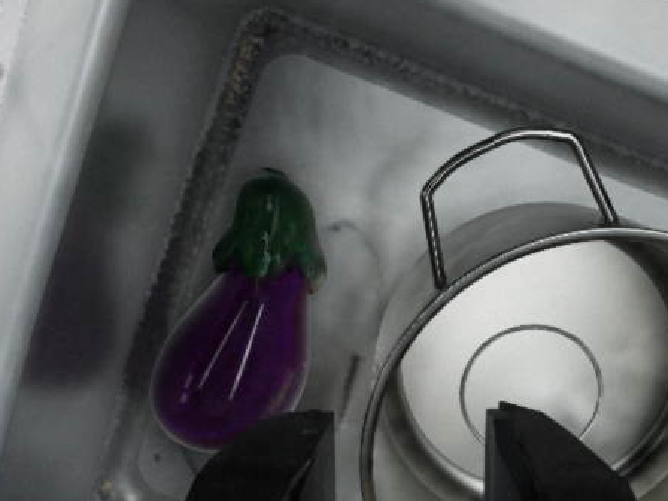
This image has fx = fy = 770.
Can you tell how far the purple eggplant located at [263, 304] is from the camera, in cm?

Close to 19.5 centimeters.

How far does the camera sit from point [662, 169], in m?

About 0.195 meters.

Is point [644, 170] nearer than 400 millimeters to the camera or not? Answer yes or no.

yes

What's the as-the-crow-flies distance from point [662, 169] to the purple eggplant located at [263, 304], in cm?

My estimate is 10.9 centimeters.

